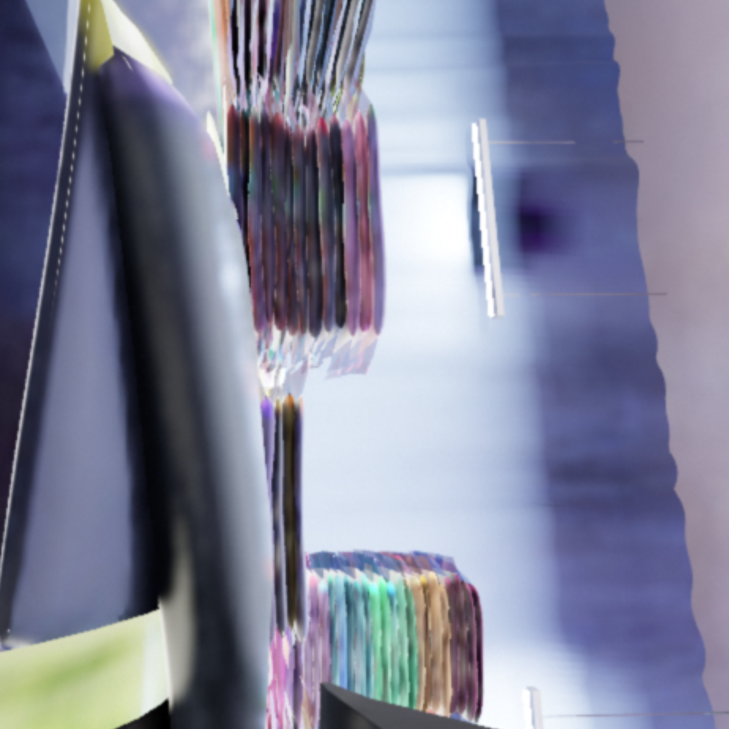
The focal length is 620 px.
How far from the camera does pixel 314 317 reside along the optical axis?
26.26 inches

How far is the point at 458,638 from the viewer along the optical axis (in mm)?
1032

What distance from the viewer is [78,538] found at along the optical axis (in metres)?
0.08

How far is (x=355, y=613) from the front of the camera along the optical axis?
1023 mm

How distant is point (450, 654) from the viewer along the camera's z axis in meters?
1.03

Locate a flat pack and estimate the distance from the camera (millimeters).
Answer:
(213, 360), 119 millimeters

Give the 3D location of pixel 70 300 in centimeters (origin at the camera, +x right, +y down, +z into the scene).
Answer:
(-4.6, -1.0, 8.9)

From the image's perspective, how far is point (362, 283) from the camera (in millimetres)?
659

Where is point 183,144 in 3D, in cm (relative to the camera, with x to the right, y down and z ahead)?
(-3.7, -4.3, 11.7)

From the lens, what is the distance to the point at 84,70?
0.344 ft

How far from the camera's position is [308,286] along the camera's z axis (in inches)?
26.39
